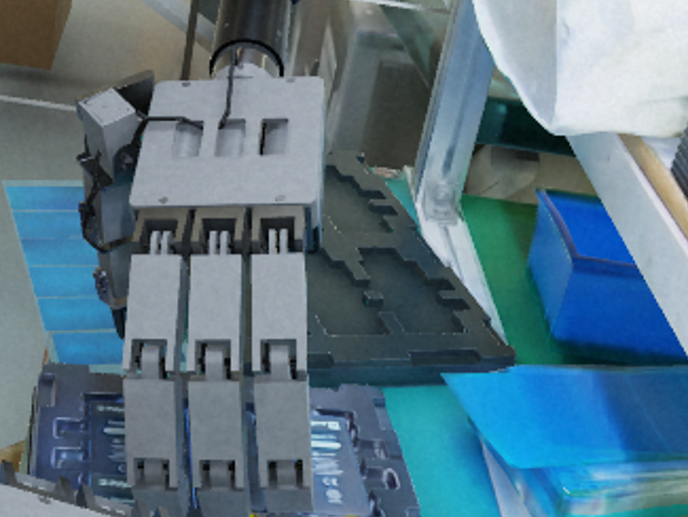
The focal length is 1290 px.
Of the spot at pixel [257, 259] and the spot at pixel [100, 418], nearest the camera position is the spot at pixel [257, 259].
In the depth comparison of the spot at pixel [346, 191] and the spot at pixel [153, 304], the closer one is the spot at pixel [153, 304].
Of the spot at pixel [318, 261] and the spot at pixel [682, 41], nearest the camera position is the spot at pixel [682, 41].
